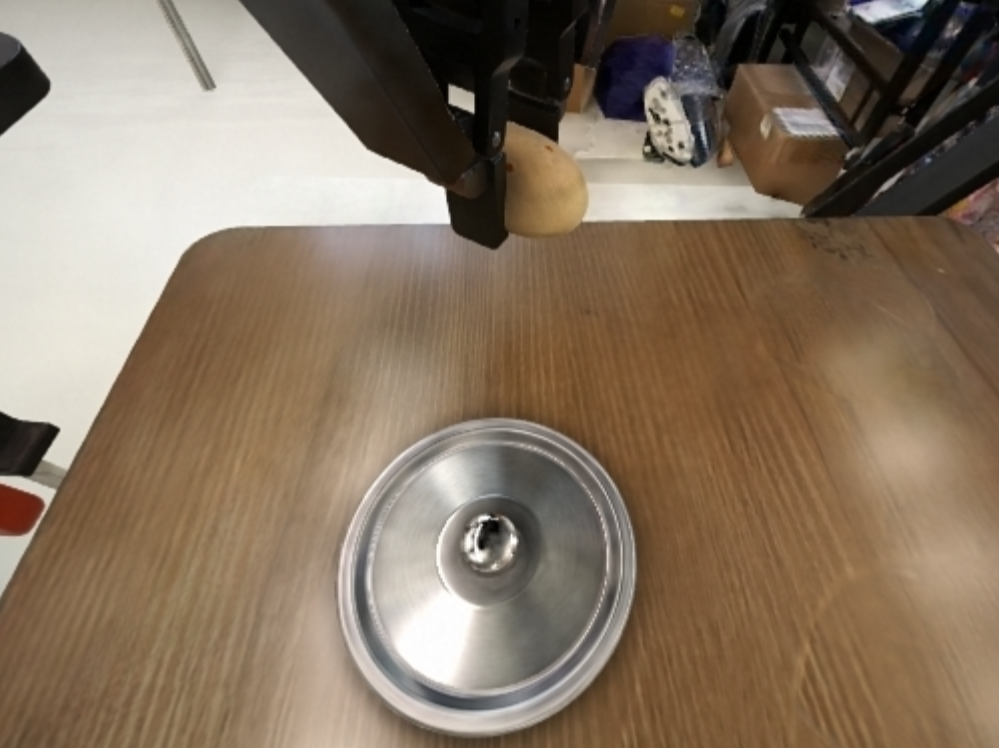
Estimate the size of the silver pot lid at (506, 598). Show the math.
True span: about 9.7 cm
Opposite edges: (380, 473), (590, 682)
Apparent span = sqrt((590 - 380)^2 + (682 - 473)^2) = 296 px
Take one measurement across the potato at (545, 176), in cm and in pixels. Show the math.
True span: about 3.6 cm
Opposite edges: (544, 136), (547, 239)
Apparent span = sqrt((547 - 544)^2 + (239 - 136)^2) = 103 px
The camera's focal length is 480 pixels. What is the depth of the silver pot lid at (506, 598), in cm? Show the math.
Depth = focal length * true span / apparent span = 480 * 9.7 / 296 = 15.7 cm
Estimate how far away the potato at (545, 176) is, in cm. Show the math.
Depth = focal length * true span / apparent span = 480 * 3.6 / 103 = 16.8 cm
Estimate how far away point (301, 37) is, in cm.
9.2
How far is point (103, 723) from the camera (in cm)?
13.2
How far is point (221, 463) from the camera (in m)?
0.177
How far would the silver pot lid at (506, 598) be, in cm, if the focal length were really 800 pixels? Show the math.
Depth = focal length * true span / apparent span = 800 * 9.7 / 296 = 26.2 cm
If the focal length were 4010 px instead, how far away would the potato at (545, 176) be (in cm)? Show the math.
Depth = focal length * true span / apparent span = 4010 * 3.6 / 103 = 140.2 cm
